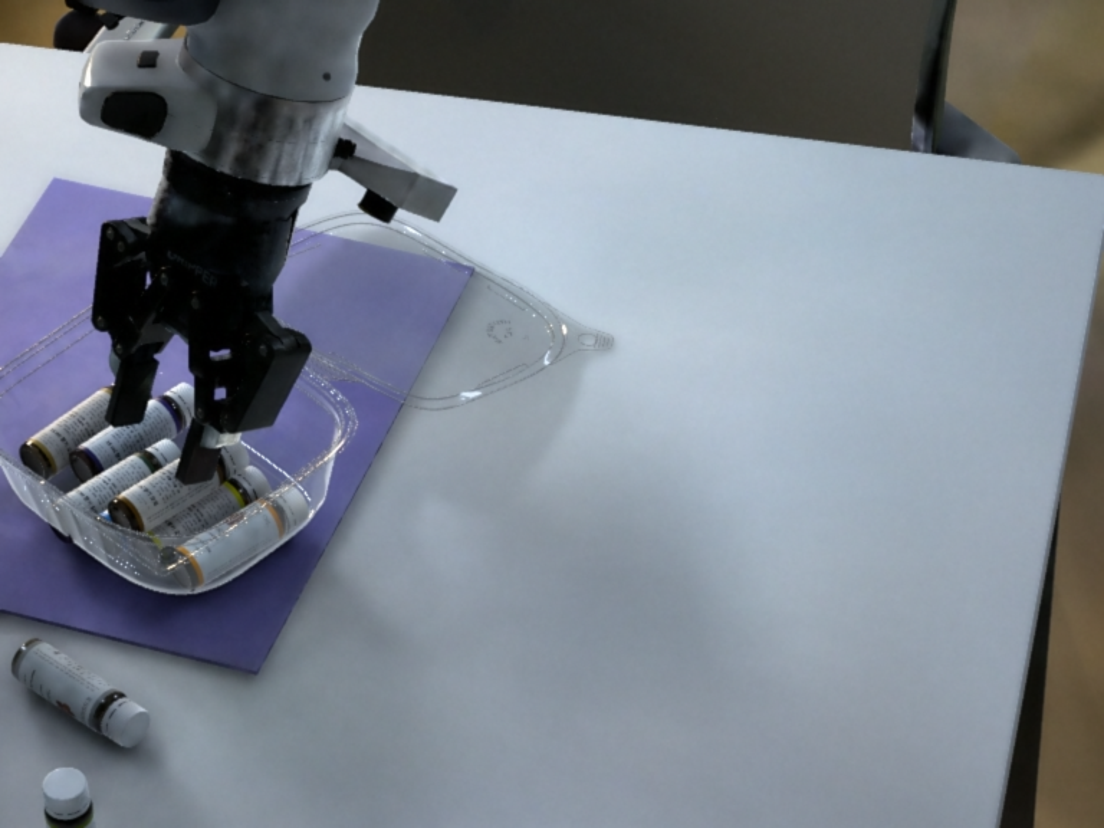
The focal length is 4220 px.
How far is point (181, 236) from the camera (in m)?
2.101
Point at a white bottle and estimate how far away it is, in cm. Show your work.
Location: (69, 683)
Edges: (53, 703), (78, 664)
Apparent span = sqrt((78 - 53)^2 + (703 - 664)^2) = 46 px
Physical span ≈ 2.3 cm
Depth = focal length * physical span / apparent span = 4220 * 2.3 / 46 = 211.0 cm
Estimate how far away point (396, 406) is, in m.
2.294
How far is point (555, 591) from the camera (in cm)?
219.3
